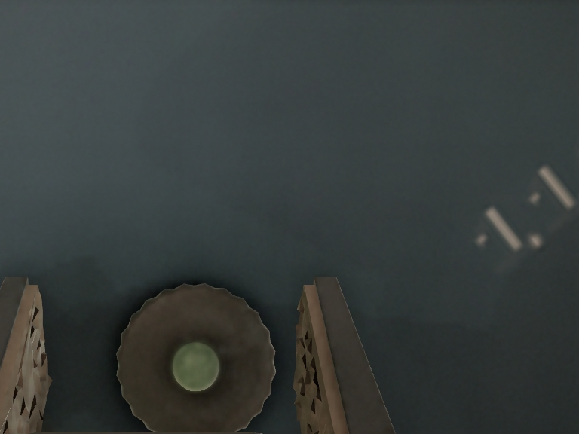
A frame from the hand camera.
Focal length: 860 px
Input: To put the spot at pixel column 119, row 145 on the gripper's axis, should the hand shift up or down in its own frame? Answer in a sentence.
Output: It's up in the gripper's frame.
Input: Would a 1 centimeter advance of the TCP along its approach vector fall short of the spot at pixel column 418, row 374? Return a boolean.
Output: true
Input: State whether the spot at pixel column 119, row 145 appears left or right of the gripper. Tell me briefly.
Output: The spot at pixel column 119, row 145? left.
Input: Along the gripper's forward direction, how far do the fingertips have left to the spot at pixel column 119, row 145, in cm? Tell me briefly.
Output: 5.5 centimeters along the approach axis.
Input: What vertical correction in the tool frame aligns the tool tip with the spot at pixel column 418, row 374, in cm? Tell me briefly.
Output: About 2.9 centimeters down.
